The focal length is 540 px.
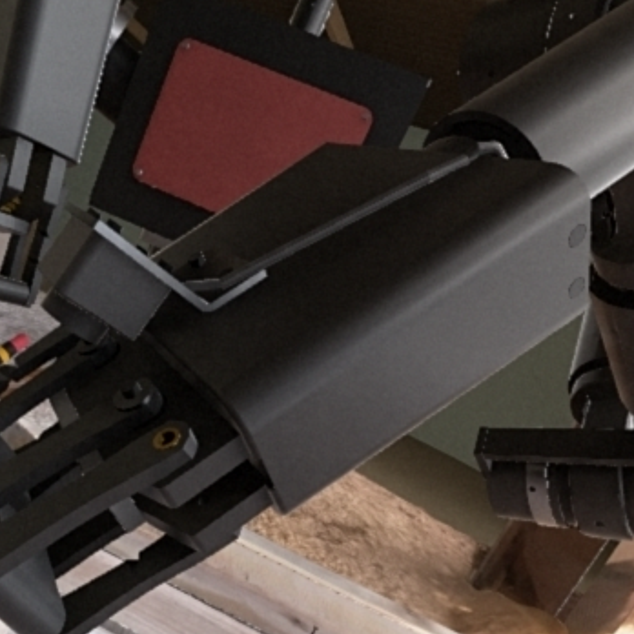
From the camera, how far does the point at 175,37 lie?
631 millimetres

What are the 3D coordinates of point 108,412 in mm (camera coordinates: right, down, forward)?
(-50, 23, 118)

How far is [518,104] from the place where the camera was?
179 mm

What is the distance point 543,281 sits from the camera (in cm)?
14.5

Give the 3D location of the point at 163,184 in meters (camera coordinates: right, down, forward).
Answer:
(-0.191, -0.155, 0.640)

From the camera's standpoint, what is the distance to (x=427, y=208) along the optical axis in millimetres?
145

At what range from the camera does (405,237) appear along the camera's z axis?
5.39 inches

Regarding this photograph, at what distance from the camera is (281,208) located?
0.171 metres

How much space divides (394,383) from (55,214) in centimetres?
16.5

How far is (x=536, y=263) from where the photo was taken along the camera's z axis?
141 mm

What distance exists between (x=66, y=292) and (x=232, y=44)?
61.0 cm

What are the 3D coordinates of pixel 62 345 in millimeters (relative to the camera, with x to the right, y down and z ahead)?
(-79, 9, 154)

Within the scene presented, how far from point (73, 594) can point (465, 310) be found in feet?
0.362

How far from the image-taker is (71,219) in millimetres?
123

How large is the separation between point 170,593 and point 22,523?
1.188 feet

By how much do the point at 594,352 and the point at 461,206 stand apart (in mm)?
462

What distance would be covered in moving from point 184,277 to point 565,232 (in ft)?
0.291

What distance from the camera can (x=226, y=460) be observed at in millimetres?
110
